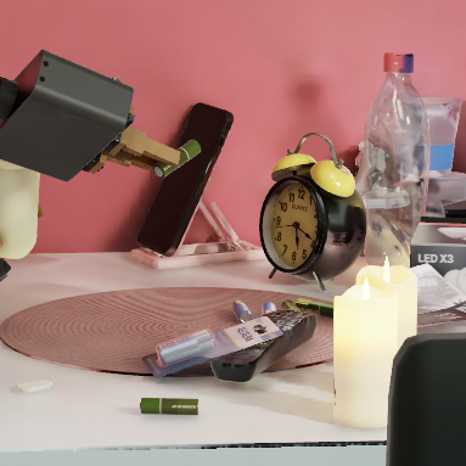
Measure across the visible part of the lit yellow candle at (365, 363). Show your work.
True size: about 12.3 cm
Endpoints: (365, 278), (365, 427)
Apparent size = 427 - 278 = 149 px
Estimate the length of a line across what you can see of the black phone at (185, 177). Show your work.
True size: about 17.8 cm
Endpoints: (154, 251), (216, 107)
Apparent size = sqrt((216 - 154)^2 + (251 - 107)^2) = 157 px
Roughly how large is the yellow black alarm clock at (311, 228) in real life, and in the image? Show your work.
True size: about 14.3 cm
Endpoints: (298, 278), (333, 148)
Apparent size = sqrt((333 - 298)^2 + (278 - 148)^2) = 135 px
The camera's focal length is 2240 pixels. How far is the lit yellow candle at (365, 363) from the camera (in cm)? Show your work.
Distance = focal length * true size / apparent size = 2240 * 12.3 / 149 = 184.9 cm
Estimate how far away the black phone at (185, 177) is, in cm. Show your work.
Distance = focal length * true size / apparent size = 2240 * 17.8 / 157 = 254.0 cm
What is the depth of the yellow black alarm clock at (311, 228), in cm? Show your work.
Distance = focal length * true size / apparent size = 2240 * 14.3 / 135 = 237.3 cm
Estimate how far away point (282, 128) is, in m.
2.596
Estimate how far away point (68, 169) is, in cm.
200.4
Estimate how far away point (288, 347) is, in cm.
208.1
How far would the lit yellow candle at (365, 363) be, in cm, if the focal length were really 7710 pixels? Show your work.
Distance = focal length * true size / apparent size = 7710 * 12.3 / 149 = 636.5 cm
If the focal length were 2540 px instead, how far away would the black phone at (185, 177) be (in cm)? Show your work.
Distance = focal length * true size / apparent size = 2540 * 17.8 / 157 = 288.0 cm
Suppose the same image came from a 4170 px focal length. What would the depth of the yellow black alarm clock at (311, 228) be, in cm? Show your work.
Distance = focal length * true size / apparent size = 4170 * 14.3 / 135 = 441.7 cm
